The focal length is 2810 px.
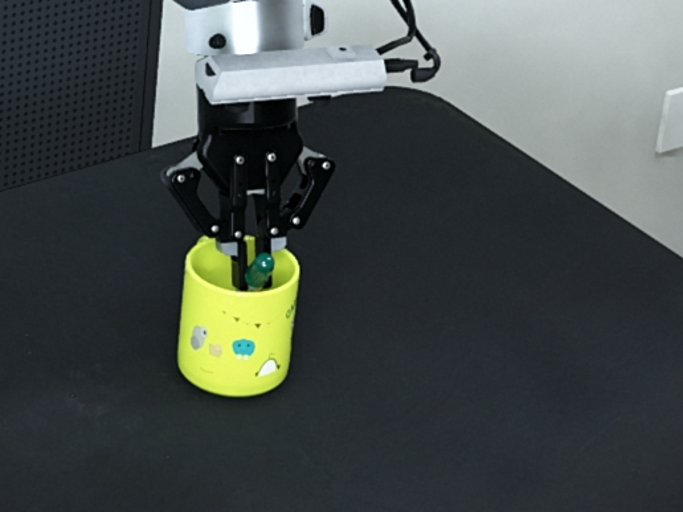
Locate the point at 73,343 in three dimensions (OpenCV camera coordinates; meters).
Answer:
(-0.208, 0.068, 2.184)

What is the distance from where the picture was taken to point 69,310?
87.55 inches

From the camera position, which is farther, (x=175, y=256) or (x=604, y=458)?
(x=175, y=256)

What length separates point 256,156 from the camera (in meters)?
2.097

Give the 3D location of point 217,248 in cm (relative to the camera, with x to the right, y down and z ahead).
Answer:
(-9.3, -0.6, 211.3)

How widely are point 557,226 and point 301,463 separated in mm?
438

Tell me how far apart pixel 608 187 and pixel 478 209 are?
1.084 meters

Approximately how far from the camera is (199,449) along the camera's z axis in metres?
2.081

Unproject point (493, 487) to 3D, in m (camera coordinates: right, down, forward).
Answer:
(0.112, 0.171, 2.078)

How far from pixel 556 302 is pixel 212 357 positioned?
333mm

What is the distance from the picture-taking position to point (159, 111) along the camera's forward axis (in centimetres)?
298.1

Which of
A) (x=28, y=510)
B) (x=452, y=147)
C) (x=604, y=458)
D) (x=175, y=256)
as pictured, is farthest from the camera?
(x=452, y=147)

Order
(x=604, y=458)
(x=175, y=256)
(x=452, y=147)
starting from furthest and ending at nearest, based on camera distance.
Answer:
1. (x=452, y=147)
2. (x=175, y=256)
3. (x=604, y=458)

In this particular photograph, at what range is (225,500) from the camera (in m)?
2.030

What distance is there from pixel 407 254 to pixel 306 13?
0.329 meters

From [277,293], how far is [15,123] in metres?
0.835

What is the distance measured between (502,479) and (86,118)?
0.970 meters

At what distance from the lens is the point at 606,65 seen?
3376mm

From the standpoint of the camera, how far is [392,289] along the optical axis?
230.1 centimetres

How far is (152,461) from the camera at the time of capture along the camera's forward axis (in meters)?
2.062

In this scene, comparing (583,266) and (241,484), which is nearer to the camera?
(241,484)

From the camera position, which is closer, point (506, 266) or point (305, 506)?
point (305, 506)

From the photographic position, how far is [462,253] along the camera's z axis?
92.95 inches
